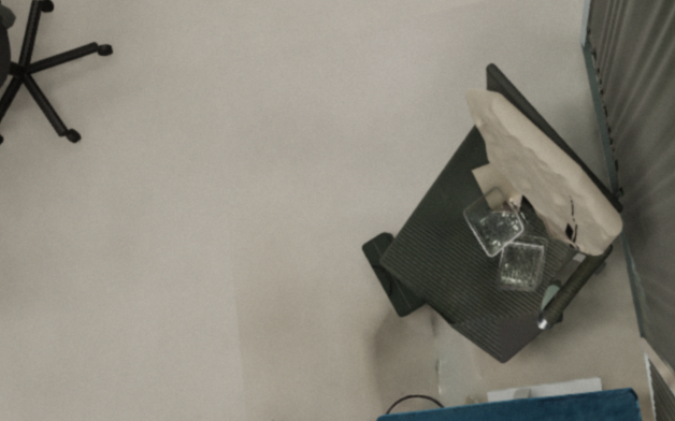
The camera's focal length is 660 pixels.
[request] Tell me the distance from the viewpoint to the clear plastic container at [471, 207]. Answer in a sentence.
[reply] The image puts the clear plastic container at [471, 207] at a depth of 180 cm.
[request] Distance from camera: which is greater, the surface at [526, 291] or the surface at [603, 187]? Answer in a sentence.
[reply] For the surface at [526, 291] versus the surface at [603, 187], the deeper object is the surface at [526, 291].
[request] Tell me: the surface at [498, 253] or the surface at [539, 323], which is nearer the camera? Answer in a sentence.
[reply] From the camera's viewpoint, the closer of the surface at [498, 253] and the surface at [539, 323] is the surface at [539, 323].
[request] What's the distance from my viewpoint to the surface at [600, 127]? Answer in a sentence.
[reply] The image puts the surface at [600, 127] at a depth of 203 cm.
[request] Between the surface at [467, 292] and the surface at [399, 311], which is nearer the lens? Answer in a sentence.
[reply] In the comparison between the surface at [399, 311] and the surface at [467, 292], the closer to the camera is the surface at [467, 292].
